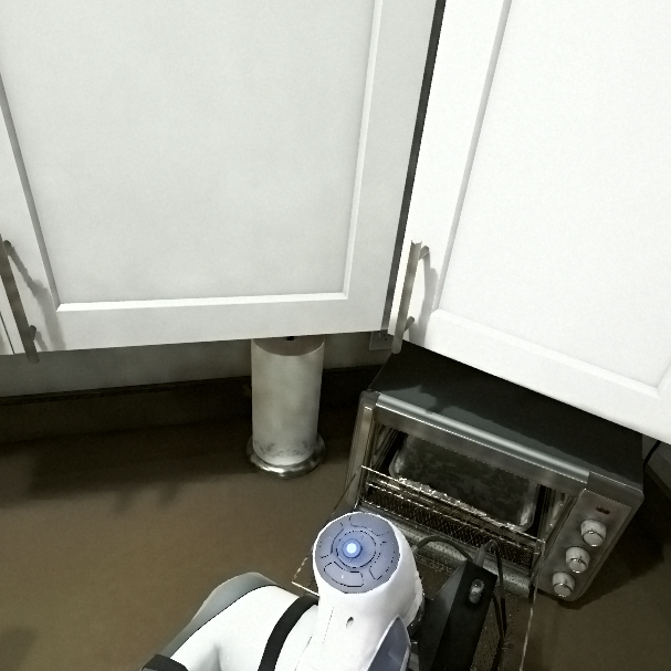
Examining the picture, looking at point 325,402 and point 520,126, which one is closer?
point 520,126

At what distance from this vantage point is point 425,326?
71.2cm

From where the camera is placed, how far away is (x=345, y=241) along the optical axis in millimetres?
666

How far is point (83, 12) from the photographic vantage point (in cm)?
48.5

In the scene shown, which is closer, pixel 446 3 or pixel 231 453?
pixel 446 3

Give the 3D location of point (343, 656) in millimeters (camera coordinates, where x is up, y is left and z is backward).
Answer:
(-244, -6, -393)

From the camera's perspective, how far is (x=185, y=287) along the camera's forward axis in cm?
65.3

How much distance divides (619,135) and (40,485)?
108.1 cm

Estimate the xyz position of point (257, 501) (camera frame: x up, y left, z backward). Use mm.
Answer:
(-323, 151, -1025)

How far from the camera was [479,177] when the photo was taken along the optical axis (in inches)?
23.52

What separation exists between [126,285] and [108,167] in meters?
0.135

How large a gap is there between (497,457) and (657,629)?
0.439 metres

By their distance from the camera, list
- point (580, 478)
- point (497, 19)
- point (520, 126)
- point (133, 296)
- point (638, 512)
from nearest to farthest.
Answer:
point (497, 19) → point (520, 126) → point (133, 296) → point (580, 478) → point (638, 512)

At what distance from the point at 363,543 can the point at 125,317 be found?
0.400 metres

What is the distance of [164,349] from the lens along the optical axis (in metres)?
1.078

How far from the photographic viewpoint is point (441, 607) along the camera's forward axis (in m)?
0.533

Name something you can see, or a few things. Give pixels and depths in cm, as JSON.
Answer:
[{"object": "paper towel roll", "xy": [287, 370], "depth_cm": 92.9}, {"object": "paper towel holder", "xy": [313, 460], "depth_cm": 110.0}]

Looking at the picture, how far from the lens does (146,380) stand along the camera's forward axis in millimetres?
1111
